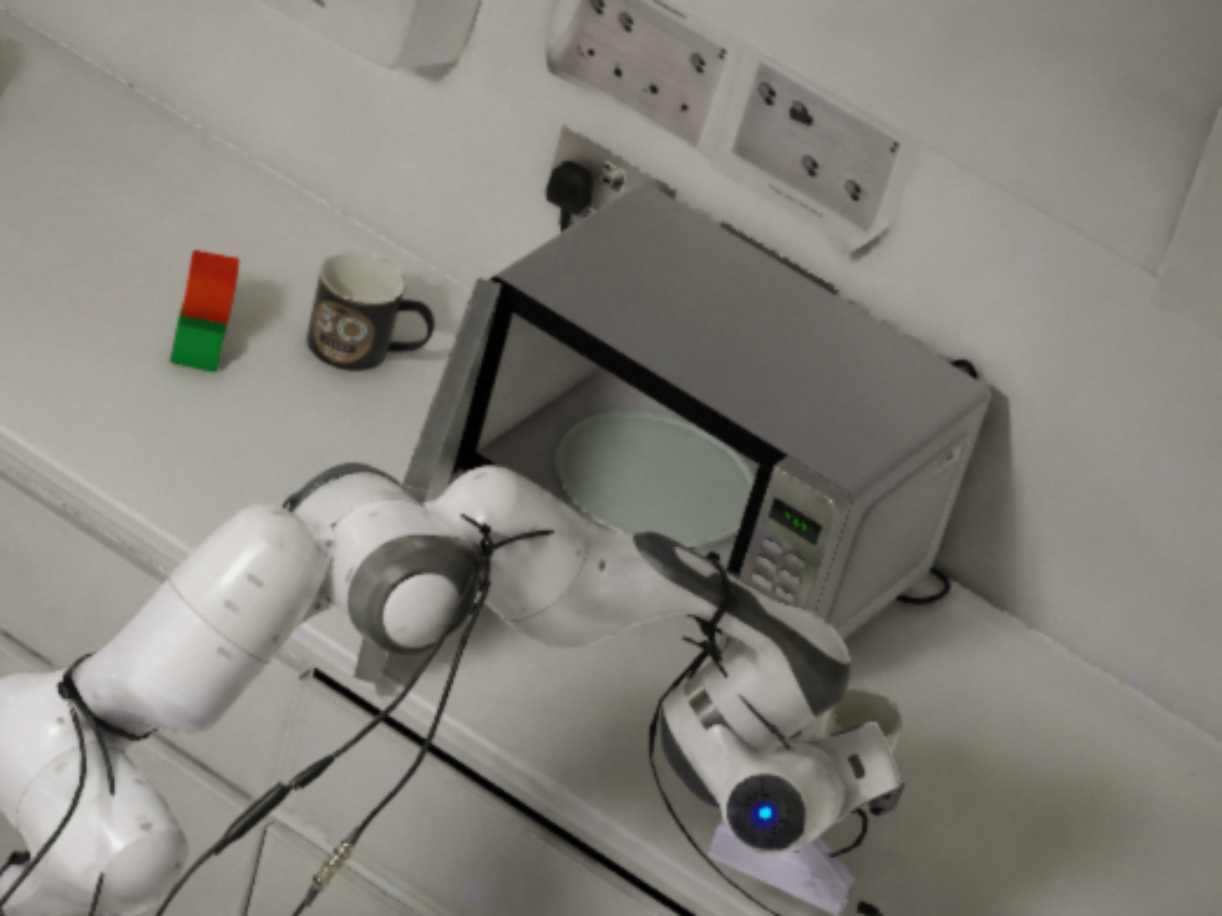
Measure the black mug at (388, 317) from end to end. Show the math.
Real span ≈ 12.7 cm
Endpoints: (313, 302), (434, 327)
Apparent span = √((434 - 313)² + (327 - 302)²) = 124 px
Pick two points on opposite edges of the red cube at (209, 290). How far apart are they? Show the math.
Real span ≈ 6.8 cm
Endpoints: (204, 319), (216, 254)
Apparent span = √((216 - 204)² + (319 - 254)²) = 66 px
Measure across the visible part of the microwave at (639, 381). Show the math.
Real span ≈ 53.1 cm
Endpoints: (462, 319), (957, 492)
Apparent span = √((957 - 462)² + (492 - 319)²) = 524 px
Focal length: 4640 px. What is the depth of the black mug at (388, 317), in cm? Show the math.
Depth = focal length · real span / apparent span = 4640 · 12.7 / 124 = 475.2 cm
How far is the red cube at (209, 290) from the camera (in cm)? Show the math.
Depth = focal length · real span / apparent span = 4640 · 6.8 / 66 = 478.1 cm
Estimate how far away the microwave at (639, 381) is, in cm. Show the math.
Depth = focal length · real span / apparent span = 4640 · 53.1 / 524 = 470.2 cm
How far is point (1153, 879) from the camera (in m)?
4.430
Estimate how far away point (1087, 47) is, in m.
4.021
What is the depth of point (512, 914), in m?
4.461
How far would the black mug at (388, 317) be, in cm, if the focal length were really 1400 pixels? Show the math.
Depth = focal length · real span / apparent span = 1400 · 12.7 / 124 = 143.4 cm
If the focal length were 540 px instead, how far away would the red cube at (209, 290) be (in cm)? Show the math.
Depth = focal length · real span / apparent span = 540 · 6.8 / 66 = 55.6 cm
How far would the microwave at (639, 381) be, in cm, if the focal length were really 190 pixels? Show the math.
Depth = focal length · real span / apparent span = 190 · 53.1 / 524 = 19.3 cm
